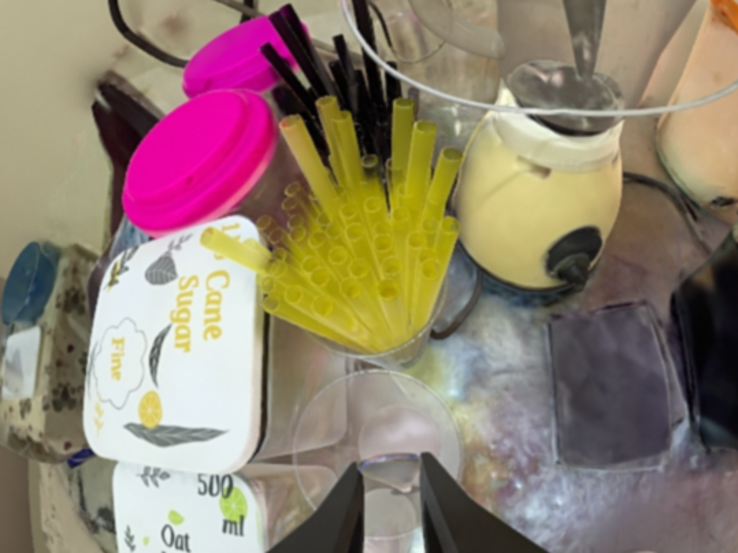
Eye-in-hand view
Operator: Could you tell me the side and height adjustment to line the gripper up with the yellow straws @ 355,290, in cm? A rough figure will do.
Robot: That's 1 cm left and 4 cm up.
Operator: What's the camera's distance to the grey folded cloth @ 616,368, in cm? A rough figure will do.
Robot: About 30 cm from the camera.
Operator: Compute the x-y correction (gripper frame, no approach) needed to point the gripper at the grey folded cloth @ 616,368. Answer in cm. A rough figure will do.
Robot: It's 23 cm right and 7 cm down.
